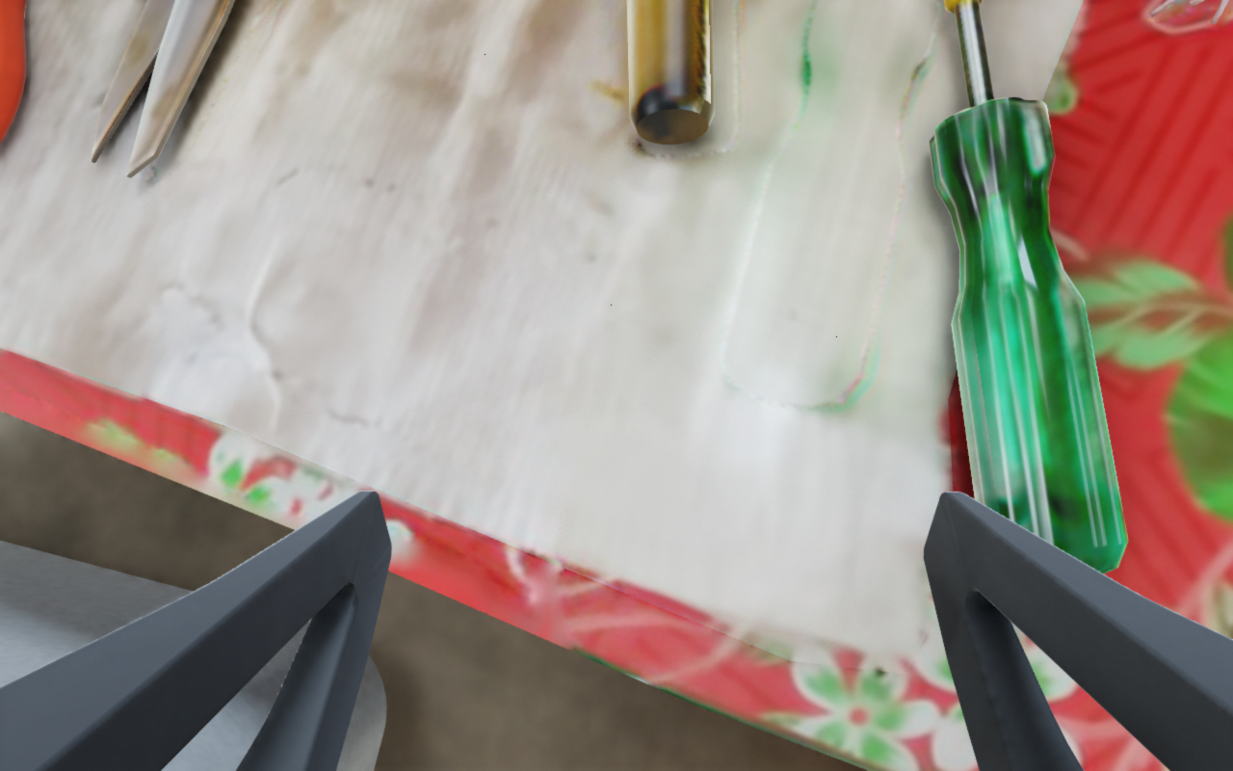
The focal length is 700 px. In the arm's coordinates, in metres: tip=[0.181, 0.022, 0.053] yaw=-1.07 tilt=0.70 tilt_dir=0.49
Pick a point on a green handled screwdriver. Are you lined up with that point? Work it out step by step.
Green handled screwdriver: pixel (1032, 435)
Where the gripper would land if lowered straight down: (647, 504)
Error right in the image ≈ 0.080 m
Error up in the image ≈ 0.017 m
Image right, in the arm's axes = (cos(yaw), sin(yaw)) = (cos(-1.07), sin(-1.07)) = (0.480, -0.877)
Image up, in the arm's axes = (-sin(yaw), cos(yaw)) = (0.877, 0.480)
Move = error right * image right + error up * image up = 0.080 * (0.480, -0.877) + 0.017 * (0.877, 0.480) = (0.053, -0.062) m
Target = tip + move = (0.181, 0.022) + (0.053, -0.062) = (0.234, -0.040) m
Length of the move = sqrt(0.053^2 + (-0.062)^2) = 0.082 m
Lined up (within 0.02 m)? 0.082 >= 0.02, so no
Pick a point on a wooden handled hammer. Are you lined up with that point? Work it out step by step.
Wooden handled hammer: pixel (672, 77)
Where the gripper would land if lowered straight down: (647, 504)
Error right in the image ≈ 0.005 m
Error up in the image ≈ 0.099 m
Image right, in the arm's axes = (cos(yaw), sin(yaw)) = (cos(-1.07), sin(-1.07)) = (0.480, -0.877)
Image up, in the arm's axes = (-sin(yaw), cos(yaw)) = (0.877, 0.480)
Move = error right * image right + error up * image up = 0.005 * (0.480, -0.877) + 0.099 * (0.877, 0.480) = (0.089, 0.043) m
Target = tip + move = (0.181, 0.022) + (0.089, 0.043) = (0.270, 0.065) m
Length of the move = sqrt(0.089^2 + 0.043^2) = 0.099 m
Lined up (within 0.02 m)? 0.099 >= 0.02, so no
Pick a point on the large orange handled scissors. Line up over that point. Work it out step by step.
Large orange handled scissors: pixel (171, 53)
Where the gripper would land if lowered straight down: (647, 504)
Error right in the image ≈ -0.125 m
Error up in the image ≈ 0.115 m
Image right, in the arm's axes = (cos(yaw), sin(yaw)) = (cos(-1.07), sin(-1.07)) = (0.480, -0.877)
Image up, in the arm's axes = (-sin(yaw), cos(yaw)) = (0.877, 0.480)
Move = error right * image right + error up * image up = -0.125 * (0.480, -0.877) + 0.115 * (0.877, 0.480) = (0.041, 0.165) m
Target = tip + move = (0.181, 0.022) + (0.041, 0.165) = (0.222, 0.187) m
Length of the move = sqrt(0.041^2 + 0.165^2) = 0.170 m
Already lined up (within 0.02 m)? 0.170 >= 0.02, so no
